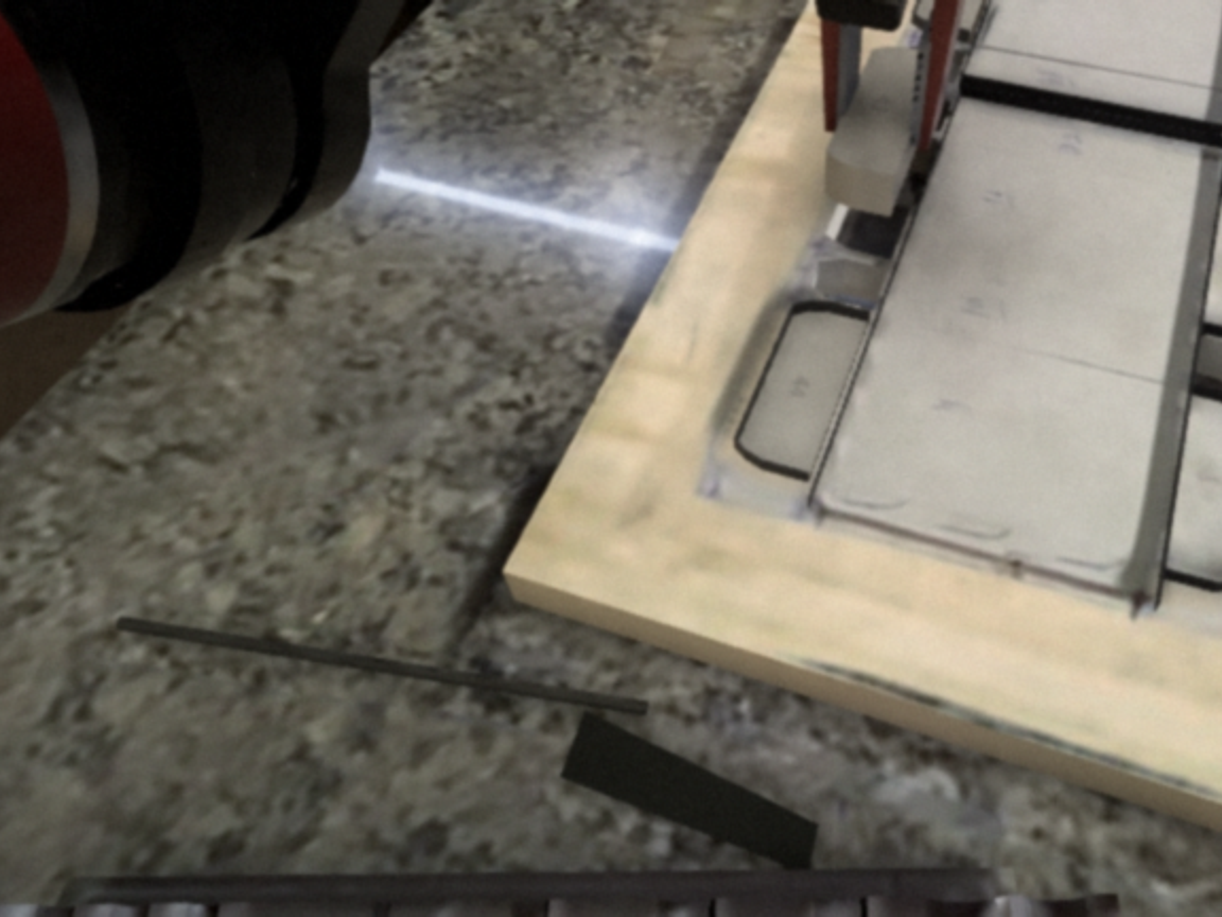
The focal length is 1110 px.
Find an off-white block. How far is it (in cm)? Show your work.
Pixel: (860, 147)
Edges: (846, 114), (912, 139)
Size in the image = √((912 - 846)² + (139 - 114)²) = 71 px
True size ≈ 2.5 cm
Depth = focal length × true size / size in the image = 1110 × 2.5 / 71 = 39.1 cm
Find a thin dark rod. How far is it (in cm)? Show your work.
Pixel: (255, 642)
Edges: (116, 622), (646, 708)
Size in the image = √((646 - 116)² + (708 - 622)²) = 537 px
True size ≈ 15.9 cm
Depth = focal length × true size / size in the image = 1110 × 15.9 / 537 = 32.9 cm
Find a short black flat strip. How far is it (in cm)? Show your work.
Pixel: (752, 820)
Edges: (572, 744), (814, 840)
Size in the image = √((814 - 572)² + (840 - 744)²) = 260 px
True size ≈ 7.1 cm
Depth = focal length × true size / size in the image = 1110 × 7.1 / 260 = 30.3 cm
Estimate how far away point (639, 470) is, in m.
0.337
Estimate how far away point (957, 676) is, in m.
0.298
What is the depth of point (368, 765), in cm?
30.5
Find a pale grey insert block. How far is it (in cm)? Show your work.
Pixel: (775, 427)
Edges: (764, 370), (839, 399)
Size in the image = √((839 - 764)² + (399 - 370)²) = 80 px
True size ≈ 2.7 cm
Depth = focal length × true size / size in the image = 1110 × 2.7 / 80 = 37.5 cm
